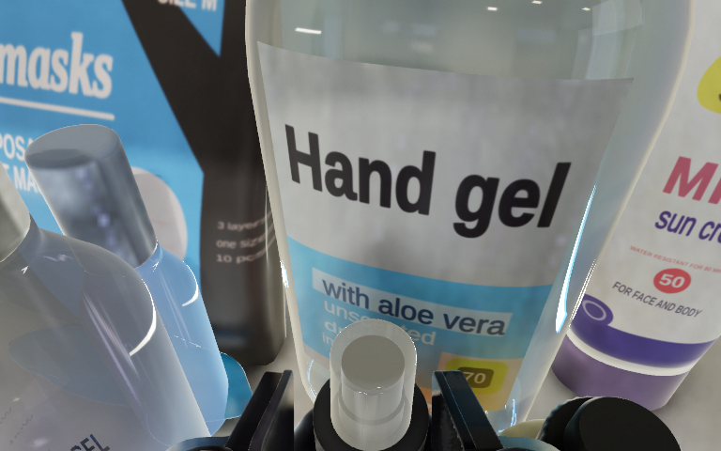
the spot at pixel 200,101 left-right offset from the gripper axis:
62 millimetres left.
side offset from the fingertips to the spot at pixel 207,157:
61 millimetres left.
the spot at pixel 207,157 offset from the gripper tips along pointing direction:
73 millimetres.
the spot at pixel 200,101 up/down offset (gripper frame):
87 millimetres up.
